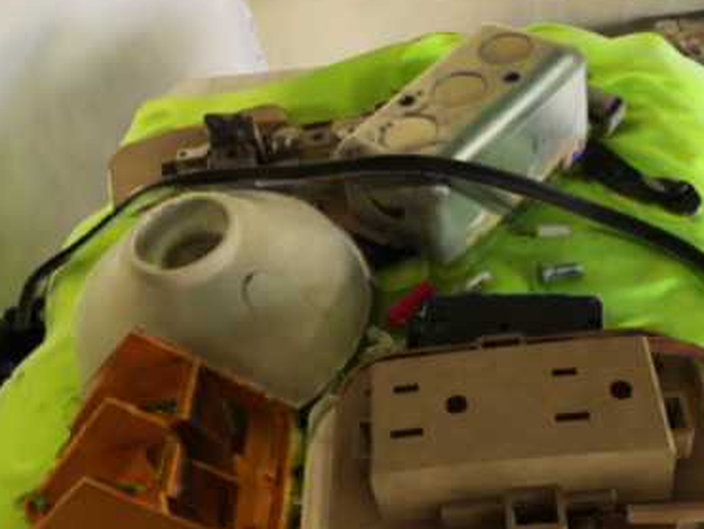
The distance from the camera to the beige electrical socket at (465, 497) is 19.7 cm.
Along the camera's viewing axis, the surface at (387, 461) is 19.4 cm out.
From the viewpoint of this photo, the orange compartmented plastic box at (210, 484) is 26.7 cm away.
Between the surface at (337, 370) and the surface at (309, 198), the more distant from the lens is the surface at (309, 198).
The estimated depth of the surface at (39, 115) from the camera is 55.1 cm.
In camera coordinates, the surface at (461, 467) has a depth of 18.8 cm.
